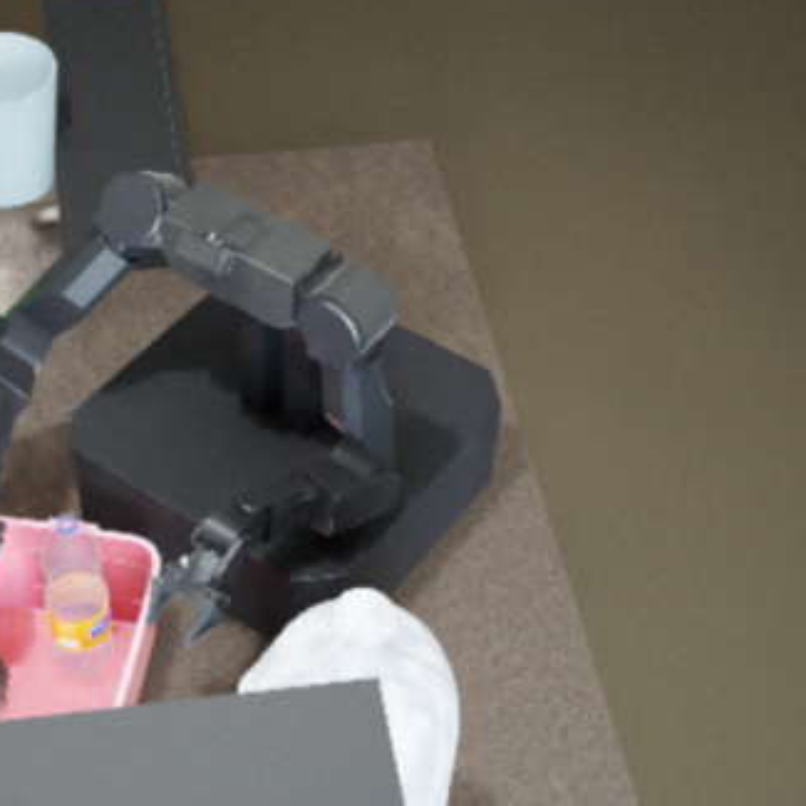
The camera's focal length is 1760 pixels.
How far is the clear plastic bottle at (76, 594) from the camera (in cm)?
291.5
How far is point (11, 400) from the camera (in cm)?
287.6
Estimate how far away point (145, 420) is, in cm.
313.9
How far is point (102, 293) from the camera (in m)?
2.910
